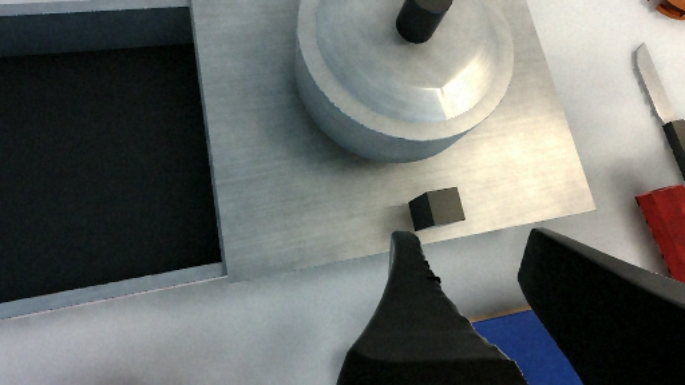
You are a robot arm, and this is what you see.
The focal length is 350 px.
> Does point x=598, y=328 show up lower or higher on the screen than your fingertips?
In the image, point x=598, y=328 appears lower than the fingertips.
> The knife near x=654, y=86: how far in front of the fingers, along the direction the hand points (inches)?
The knife near x=654, y=86 is 6.6in ahead.
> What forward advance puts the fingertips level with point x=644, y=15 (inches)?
Something like 8.2in.
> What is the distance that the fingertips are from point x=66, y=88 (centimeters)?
20.6cm in a straight line.
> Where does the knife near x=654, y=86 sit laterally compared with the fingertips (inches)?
It comes to 7.7in to the right.
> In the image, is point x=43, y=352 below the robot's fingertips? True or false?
True.
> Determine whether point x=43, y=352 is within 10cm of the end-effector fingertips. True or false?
false
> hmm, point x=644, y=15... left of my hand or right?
Right for point x=644, y=15.
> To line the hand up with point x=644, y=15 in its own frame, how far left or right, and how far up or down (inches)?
Shift 8.1in to the right and 3.3in up.
